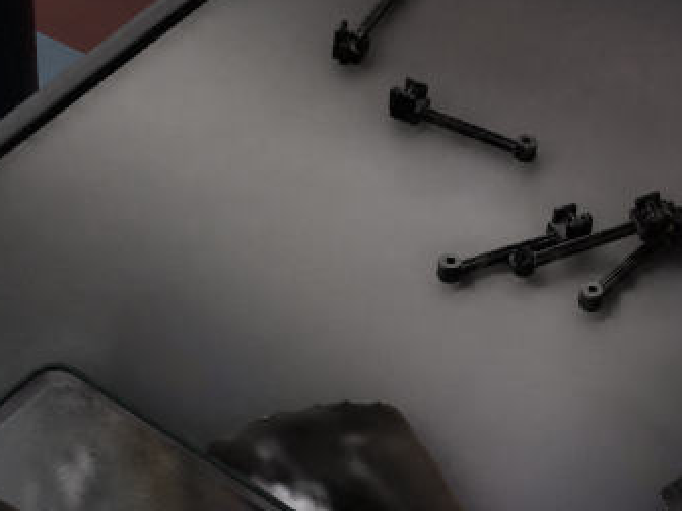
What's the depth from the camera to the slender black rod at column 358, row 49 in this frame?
766 mm
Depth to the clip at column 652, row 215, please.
691 mm
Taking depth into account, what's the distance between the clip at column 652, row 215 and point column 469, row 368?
73 mm
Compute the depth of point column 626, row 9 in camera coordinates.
801 mm
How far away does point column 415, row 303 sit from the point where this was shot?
685 mm
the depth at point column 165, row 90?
756 mm
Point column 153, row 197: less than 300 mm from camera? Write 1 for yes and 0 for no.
0
